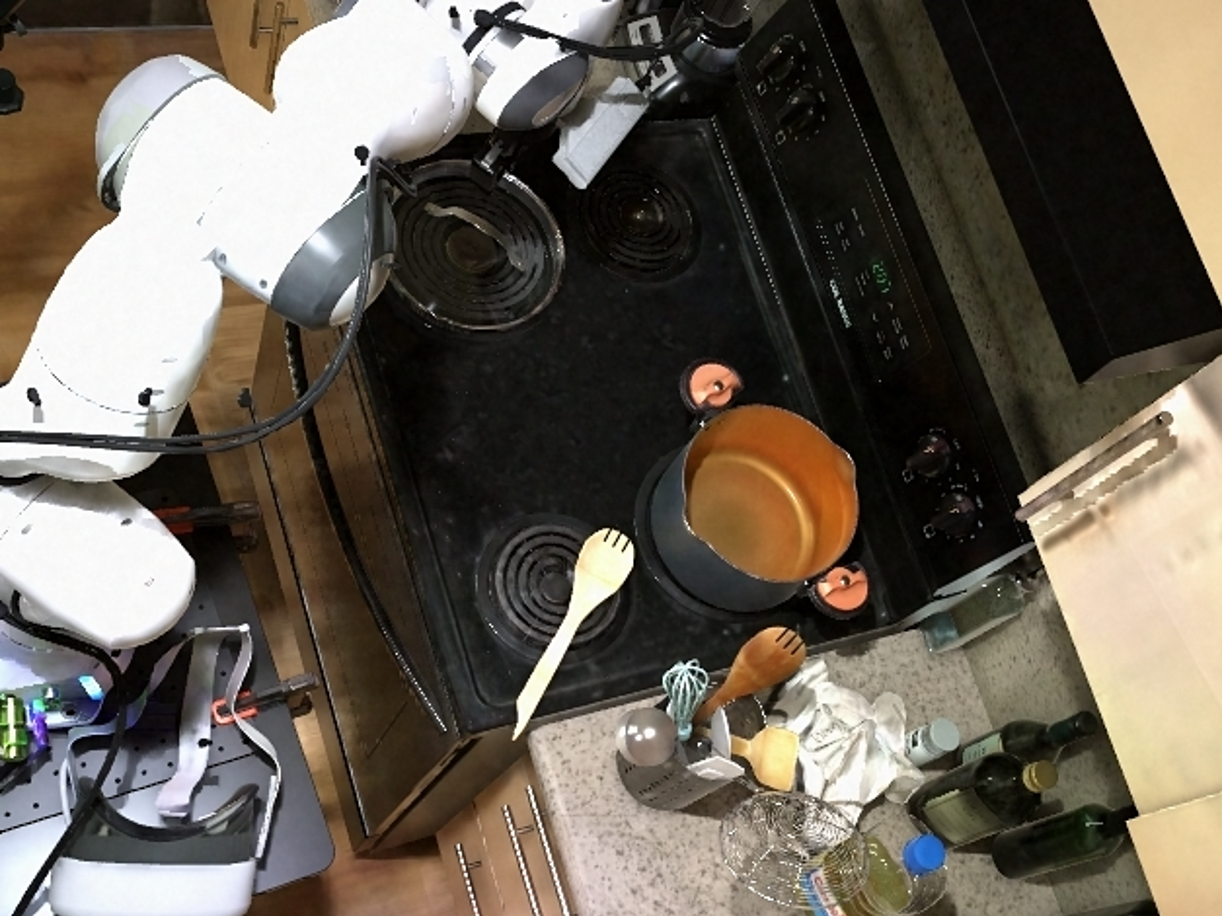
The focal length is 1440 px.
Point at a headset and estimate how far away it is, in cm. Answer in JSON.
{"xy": [131, 877], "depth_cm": 135.4}
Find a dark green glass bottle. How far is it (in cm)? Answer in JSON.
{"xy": [1055, 840], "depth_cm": 171.0}
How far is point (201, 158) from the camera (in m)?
0.96
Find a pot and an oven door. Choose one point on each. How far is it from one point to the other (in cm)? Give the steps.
Pot: pixel (747, 499), depth ≈ 181.1 cm
Oven door: pixel (384, 731), depth ≈ 194.2 cm
Gap across the image ≈ 57.9 cm
Depth gap = 194.2 - 181.1 = 13.1 cm
Total distance = sqrt(gap across the image^2 + depth gap^2) = sqrt(57.9^2 + 13.1^2) = 59.4 cm
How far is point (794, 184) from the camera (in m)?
1.81
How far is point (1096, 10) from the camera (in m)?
1.07
